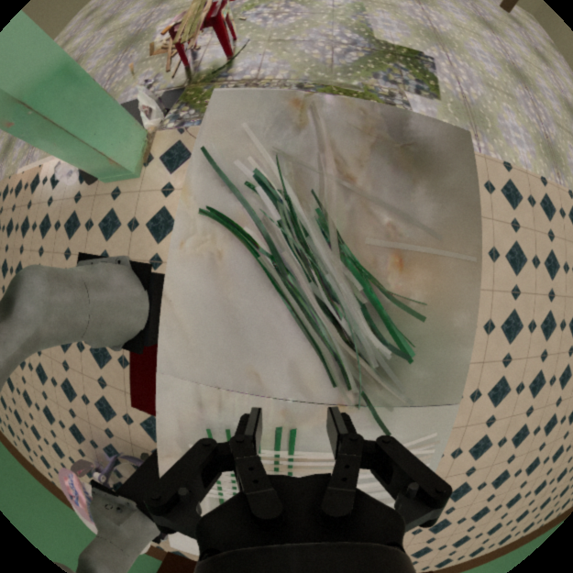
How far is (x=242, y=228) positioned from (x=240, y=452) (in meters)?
0.357

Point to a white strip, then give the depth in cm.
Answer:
(436, 251), 40.8 cm

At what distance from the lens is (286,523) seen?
7.0 cm

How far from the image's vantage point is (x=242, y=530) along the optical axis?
6.6 centimetres

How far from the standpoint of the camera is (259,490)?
0.277 ft

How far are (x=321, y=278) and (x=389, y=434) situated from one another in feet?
1.051

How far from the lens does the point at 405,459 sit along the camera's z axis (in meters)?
0.101

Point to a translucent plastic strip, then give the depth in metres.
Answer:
[272,270], 0.400 metres

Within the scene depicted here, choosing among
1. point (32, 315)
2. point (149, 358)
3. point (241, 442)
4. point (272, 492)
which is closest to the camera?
point (272, 492)

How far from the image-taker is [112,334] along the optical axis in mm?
354

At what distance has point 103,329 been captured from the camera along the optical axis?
12.65 inches

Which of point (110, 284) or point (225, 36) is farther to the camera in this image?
point (225, 36)

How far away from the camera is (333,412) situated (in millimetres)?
160

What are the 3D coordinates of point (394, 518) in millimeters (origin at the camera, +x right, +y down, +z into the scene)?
(42, 93, 67)

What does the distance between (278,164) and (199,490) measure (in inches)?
17.56

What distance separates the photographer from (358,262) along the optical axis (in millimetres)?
414

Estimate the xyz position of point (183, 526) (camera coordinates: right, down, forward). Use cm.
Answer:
(-4.2, 10.0, 6.7)

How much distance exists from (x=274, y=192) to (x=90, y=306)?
34.0cm

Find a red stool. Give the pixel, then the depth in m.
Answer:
(224, 39), 0.956 m

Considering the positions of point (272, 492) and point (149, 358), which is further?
point (149, 358)

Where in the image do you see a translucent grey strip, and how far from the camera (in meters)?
(385,380), 0.394 meters
